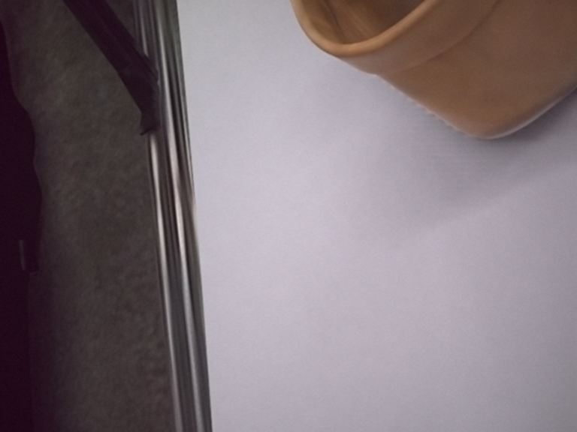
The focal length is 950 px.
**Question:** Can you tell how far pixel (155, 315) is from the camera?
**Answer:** Around 1.38 meters

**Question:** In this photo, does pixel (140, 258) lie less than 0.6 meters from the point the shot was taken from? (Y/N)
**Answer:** N

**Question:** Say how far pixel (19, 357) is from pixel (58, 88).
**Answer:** Around 0.50 meters

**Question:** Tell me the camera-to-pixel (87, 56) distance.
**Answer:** Around 1.67 meters

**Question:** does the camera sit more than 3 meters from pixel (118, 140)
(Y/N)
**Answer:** N

